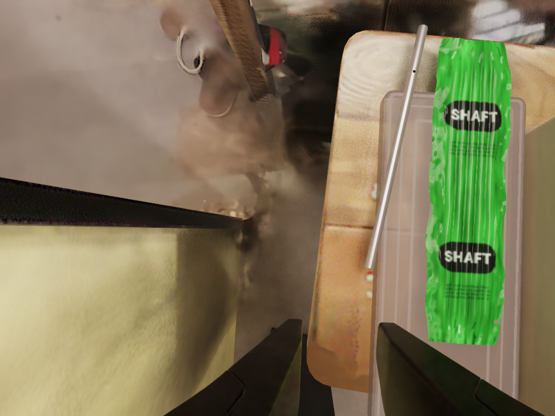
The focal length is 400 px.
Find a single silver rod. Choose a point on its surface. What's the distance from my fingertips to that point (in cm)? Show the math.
Where the fingertips would meet: at (339, 340), depth ≈ 10.7 cm
Single silver rod: at (388, 181), depth ≈ 32.0 cm
Forward = object depth − fingertip depth = 32.0 − 10.7 = 21.3 cm
Right of the fingertips ≈ 5.1 cm
Down from the fingertips ≈ -5.5 cm
Total distance = √(forward² + right² + down²) = √(21.3² + 5.1² + (-5.5)²) = 22.6 cm
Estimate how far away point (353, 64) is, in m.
0.354
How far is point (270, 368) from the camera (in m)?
0.073
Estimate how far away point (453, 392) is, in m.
0.067
